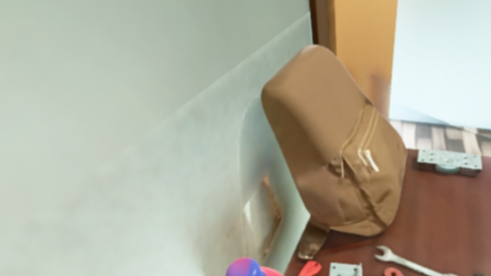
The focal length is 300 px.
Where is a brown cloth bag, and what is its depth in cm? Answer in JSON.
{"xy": [310, 117], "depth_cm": 44.4}
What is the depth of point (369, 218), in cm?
49.5
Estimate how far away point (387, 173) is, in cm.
53.6
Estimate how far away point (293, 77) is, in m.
0.46
